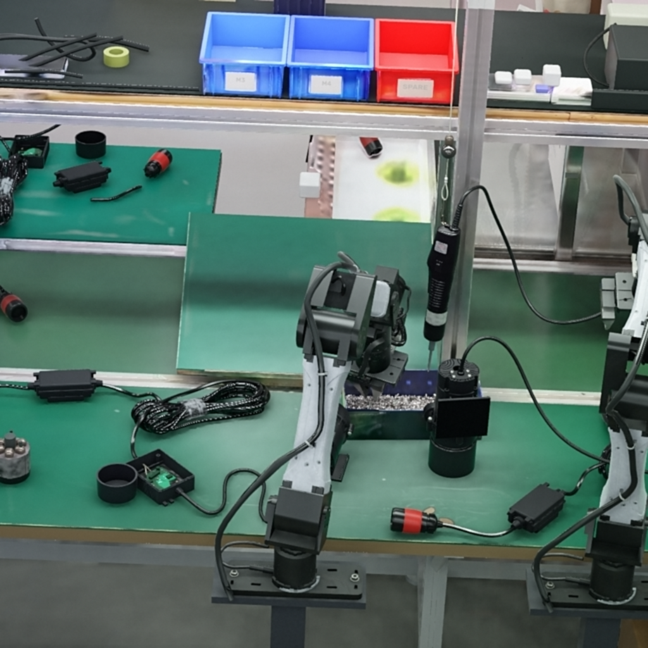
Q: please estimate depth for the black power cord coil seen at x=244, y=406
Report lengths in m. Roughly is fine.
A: Around 3.4 meters
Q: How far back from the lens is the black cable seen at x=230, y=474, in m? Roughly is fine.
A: Around 3.2 meters
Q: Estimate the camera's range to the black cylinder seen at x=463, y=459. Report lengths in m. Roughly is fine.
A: Around 3.2 meters
